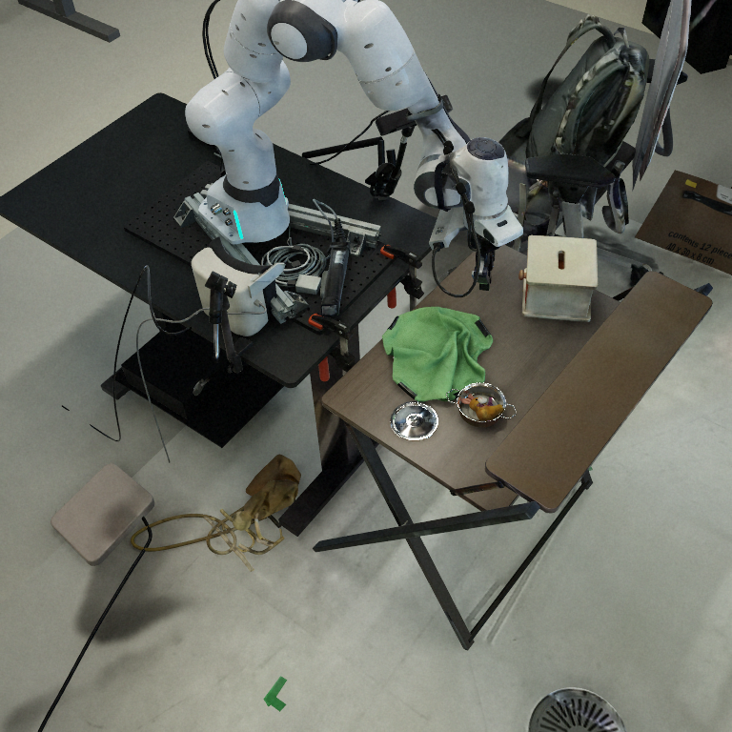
[INFO] straight-line distance pixel <561, 629> to the silver pot lid @ <415, 420>: 0.83 meters
[INFO] straight-line distance pixel <456, 336> to the green rucksack @ <593, 97>: 0.93 meters
[INFO] straight-line distance the green cloth @ <419, 344> to the wooden box @ <576, 290>: 0.35 meters
